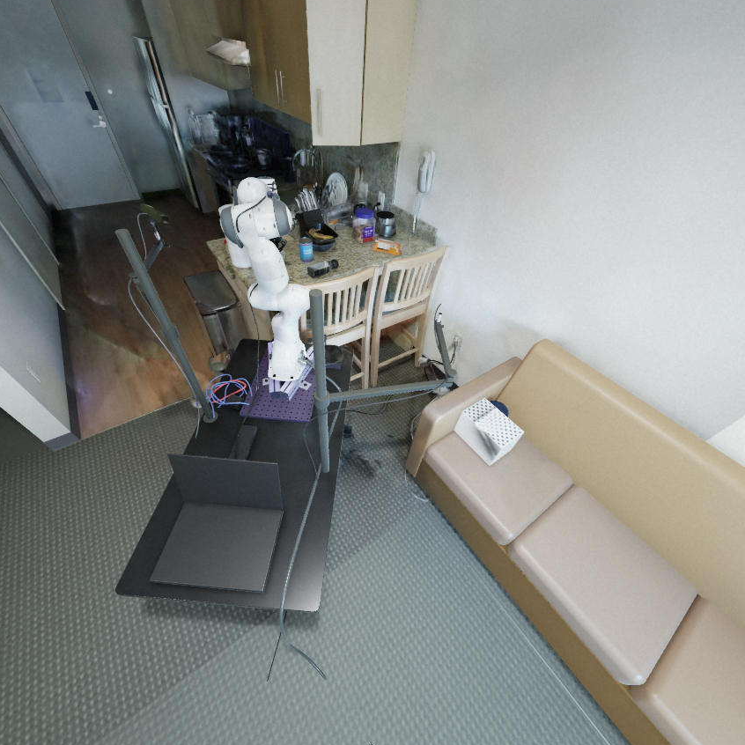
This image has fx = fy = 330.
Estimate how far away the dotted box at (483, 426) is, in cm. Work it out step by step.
Physical size ≈ 28.7 cm
Opposite edges: (466, 408), (508, 451)
Size in pixels = √((508 - 466)² + (451 - 408)²) = 60 px
Distance = focal length × physical size / size in pixels = 330 × 28.7 / 60 = 157.8 cm
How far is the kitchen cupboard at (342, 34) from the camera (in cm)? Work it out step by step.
Physical size ≈ 27.3 cm
Opposite edges: (307, 34), (364, 34)
Size in pixels = 364 - 307 = 57 px
Distance = focal length × physical size / size in pixels = 330 × 27.3 / 57 = 158.1 cm
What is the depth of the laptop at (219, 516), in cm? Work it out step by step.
Physical size ≈ 37.6 cm
Opposite edges: (212, 588), (225, 457)
Size in pixels = √((225 - 212)² + (588 - 457)²) = 132 px
Distance = focal length × physical size / size in pixels = 330 × 37.6 / 132 = 94.0 cm
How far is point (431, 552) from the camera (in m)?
1.751
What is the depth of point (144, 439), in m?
2.106
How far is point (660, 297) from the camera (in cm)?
126.5
